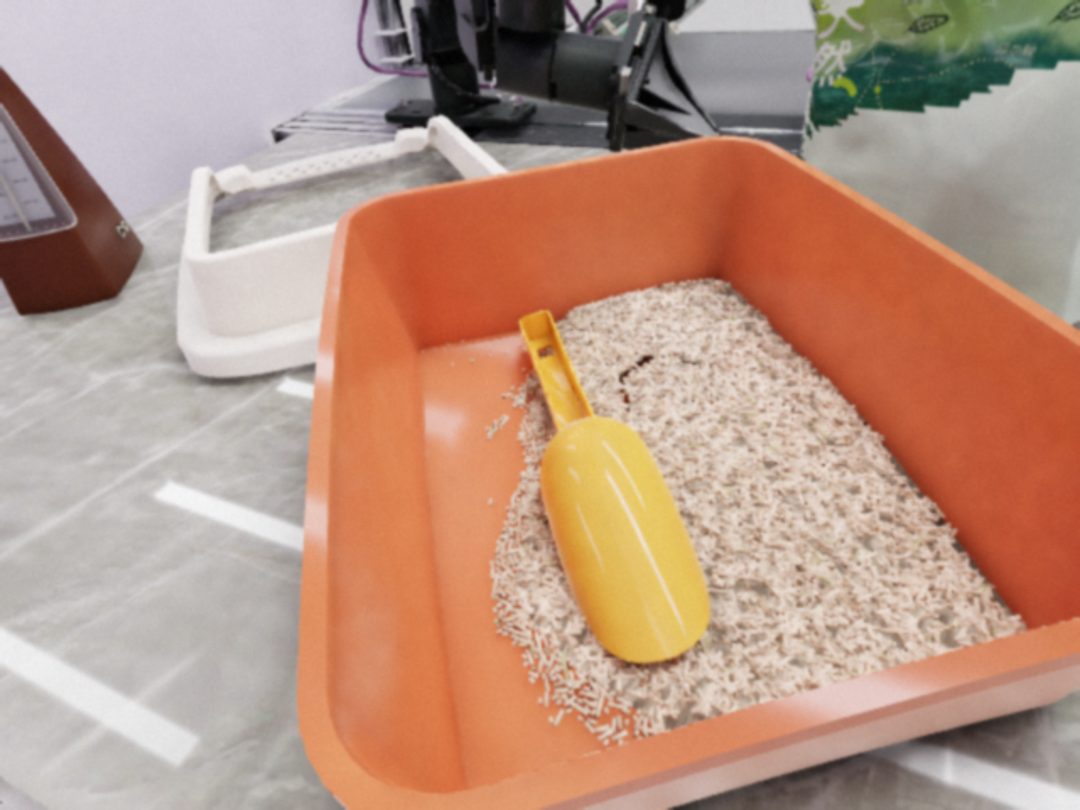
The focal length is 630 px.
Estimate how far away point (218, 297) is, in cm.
42.6
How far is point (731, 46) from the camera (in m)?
0.999
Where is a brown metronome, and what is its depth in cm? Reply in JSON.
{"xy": [98, 253], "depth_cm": 54.9}
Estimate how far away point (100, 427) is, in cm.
41.9
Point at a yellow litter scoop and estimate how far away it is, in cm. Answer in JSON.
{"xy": [583, 485], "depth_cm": 27.2}
